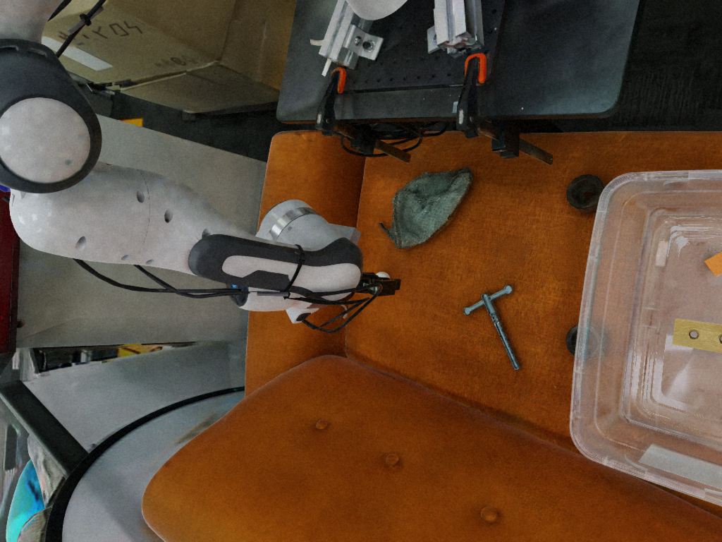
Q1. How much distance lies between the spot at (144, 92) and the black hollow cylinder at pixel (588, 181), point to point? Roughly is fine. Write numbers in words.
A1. One hundred eighty-four centimetres.

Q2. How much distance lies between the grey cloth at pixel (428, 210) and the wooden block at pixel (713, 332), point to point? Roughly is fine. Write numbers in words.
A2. Fifty-two centimetres.

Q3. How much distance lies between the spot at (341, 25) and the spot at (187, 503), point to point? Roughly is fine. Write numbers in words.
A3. Eighty-three centimetres.

